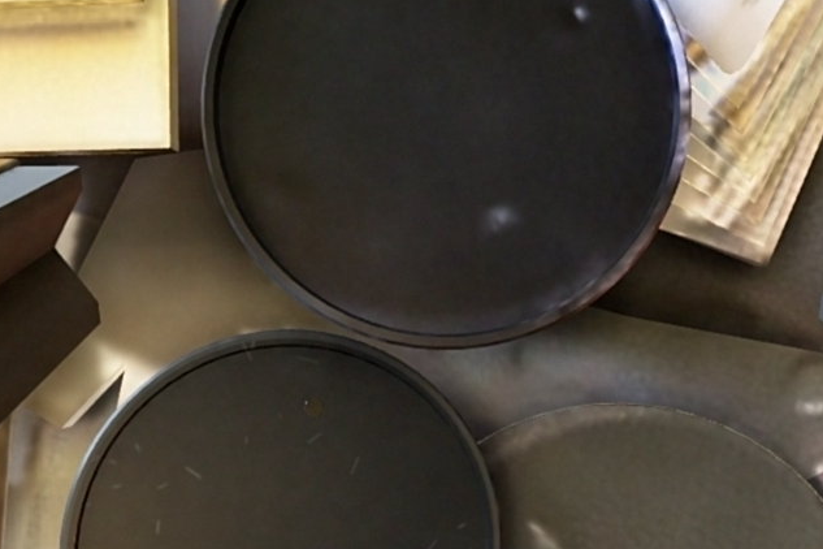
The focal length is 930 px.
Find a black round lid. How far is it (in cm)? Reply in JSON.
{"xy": [434, 76], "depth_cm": 14.7}
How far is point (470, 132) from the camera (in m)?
0.146
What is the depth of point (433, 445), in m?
0.162
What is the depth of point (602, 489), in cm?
17.2
